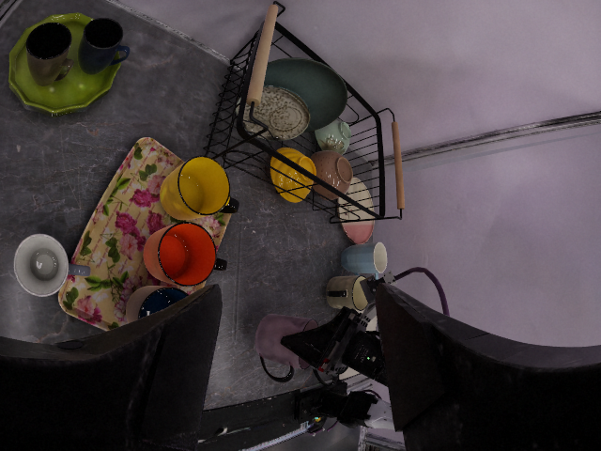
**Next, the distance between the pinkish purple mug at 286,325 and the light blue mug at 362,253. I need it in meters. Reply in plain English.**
Going straight from the pinkish purple mug at 286,325 to the light blue mug at 362,253 covers 0.344 m.

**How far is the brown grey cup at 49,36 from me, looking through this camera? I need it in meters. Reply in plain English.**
The brown grey cup at 49,36 appears at a camera distance of 0.220 m.

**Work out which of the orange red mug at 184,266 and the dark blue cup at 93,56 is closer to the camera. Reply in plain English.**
Of the orange red mug at 184,266 and the dark blue cup at 93,56, nearest the camera position is the dark blue cup.

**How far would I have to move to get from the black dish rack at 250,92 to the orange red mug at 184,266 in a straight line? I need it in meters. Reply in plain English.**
The distance separating the black dish rack at 250,92 and the orange red mug at 184,266 is roughly 0.284 m.

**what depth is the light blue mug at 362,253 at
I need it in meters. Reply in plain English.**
The z-distance from the camera to the light blue mug at 362,253 is 0.723 m.

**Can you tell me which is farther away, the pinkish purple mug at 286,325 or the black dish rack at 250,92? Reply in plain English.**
Of the pinkish purple mug at 286,325 and the black dish rack at 250,92, the one sitting further away is the pinkish purple mug.

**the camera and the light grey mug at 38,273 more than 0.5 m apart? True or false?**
False.

